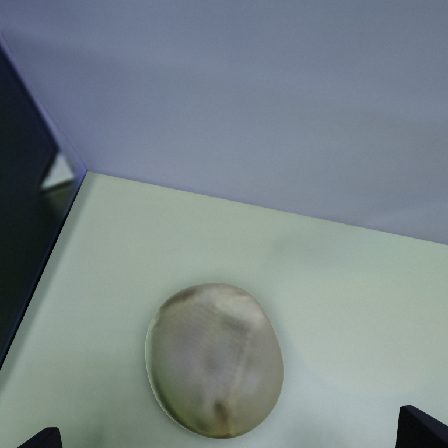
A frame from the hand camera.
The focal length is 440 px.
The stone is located 43 millimeters from the end effector's fingertips.
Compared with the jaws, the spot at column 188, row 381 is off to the left.
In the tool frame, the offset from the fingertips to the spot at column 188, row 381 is 13 millimeters to the left, 16 millimeters down and 42 millimeters forward.
